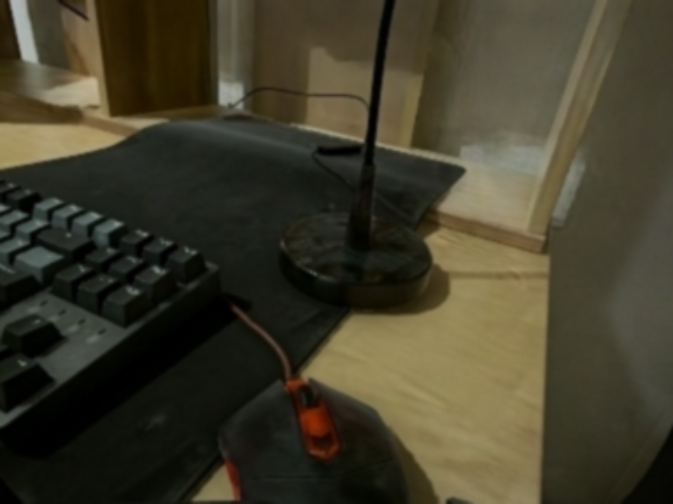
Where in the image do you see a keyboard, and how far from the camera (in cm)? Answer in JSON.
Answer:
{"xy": [32, 342], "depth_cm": 19.2}

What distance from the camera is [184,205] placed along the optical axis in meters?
0.408

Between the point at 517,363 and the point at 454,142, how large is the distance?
19.94 inches

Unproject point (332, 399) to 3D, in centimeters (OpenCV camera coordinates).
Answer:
(-0.2, 6.4, 18.2)

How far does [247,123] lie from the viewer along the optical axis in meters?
0.675

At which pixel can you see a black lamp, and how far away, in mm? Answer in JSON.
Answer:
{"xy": [382, 254], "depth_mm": 317}

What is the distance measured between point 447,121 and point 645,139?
10.84 inches

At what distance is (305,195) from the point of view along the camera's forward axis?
1.460 feet

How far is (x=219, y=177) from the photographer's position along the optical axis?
1.552 ft

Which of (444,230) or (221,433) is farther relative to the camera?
(444,230)

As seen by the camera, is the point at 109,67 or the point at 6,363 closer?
the point at 6,363

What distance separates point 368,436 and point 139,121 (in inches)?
23.67

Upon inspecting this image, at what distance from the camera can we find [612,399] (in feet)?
2.439

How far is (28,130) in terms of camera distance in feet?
1.894

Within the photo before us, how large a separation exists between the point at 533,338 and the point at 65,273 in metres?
0.292

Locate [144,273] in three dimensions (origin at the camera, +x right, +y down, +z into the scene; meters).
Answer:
(-0.106, 0.012, 0.232)

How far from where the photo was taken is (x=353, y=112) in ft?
2.243

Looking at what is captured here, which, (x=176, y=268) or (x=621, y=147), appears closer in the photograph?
(x=176, y=268)

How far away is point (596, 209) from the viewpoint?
641 mm
